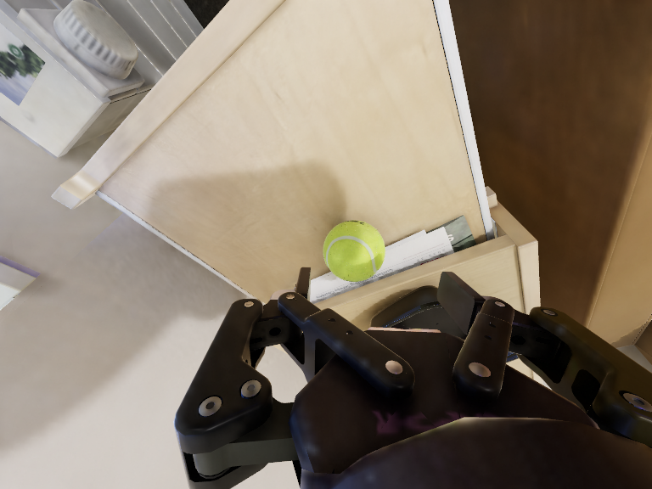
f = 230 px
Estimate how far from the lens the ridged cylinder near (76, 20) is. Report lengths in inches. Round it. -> About 9 inches
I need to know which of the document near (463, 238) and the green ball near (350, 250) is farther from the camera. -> The document
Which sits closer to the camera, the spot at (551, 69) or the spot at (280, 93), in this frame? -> The spot at (280, 93)
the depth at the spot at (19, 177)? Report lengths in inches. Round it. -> About 11 inches
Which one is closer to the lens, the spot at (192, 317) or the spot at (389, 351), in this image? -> The spot at (389, 351)
